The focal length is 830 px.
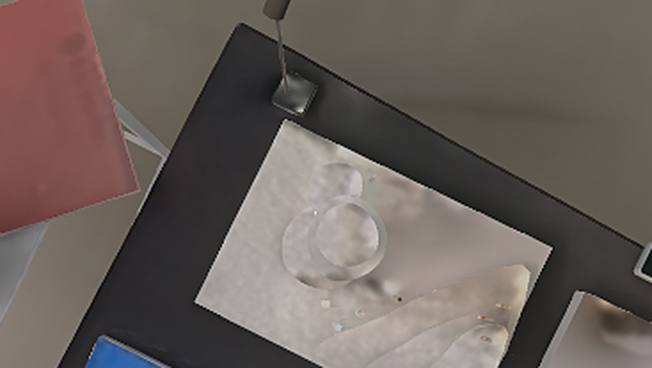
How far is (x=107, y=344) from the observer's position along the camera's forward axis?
4.440 ft

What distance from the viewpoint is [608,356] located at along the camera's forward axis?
1.367 metres

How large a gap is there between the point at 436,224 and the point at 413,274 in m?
0.089

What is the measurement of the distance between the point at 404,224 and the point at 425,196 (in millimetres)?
58

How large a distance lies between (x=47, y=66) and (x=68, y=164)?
0.170 metres

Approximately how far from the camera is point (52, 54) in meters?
1.394

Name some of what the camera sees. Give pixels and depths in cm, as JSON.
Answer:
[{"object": "large red book", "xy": [43, 47], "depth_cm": 139.5}, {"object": "white model", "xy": [400, 308], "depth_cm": 133.6}]

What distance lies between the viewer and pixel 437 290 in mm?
1341

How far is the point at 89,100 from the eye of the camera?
1.387 m

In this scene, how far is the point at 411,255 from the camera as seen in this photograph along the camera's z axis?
136.7 centimetres

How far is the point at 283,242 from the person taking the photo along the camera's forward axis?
131.4 cm

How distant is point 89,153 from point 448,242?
2.005ft

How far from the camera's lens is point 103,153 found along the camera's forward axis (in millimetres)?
1378

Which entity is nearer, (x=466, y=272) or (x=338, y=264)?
(x=338, y=264)

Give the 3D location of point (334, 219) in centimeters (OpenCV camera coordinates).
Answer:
(1.2, 5.3, 124.0)

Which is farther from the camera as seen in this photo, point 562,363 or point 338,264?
point 562,363

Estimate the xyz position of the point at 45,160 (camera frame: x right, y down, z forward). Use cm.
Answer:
(-47.2, -4.0, 137.4)
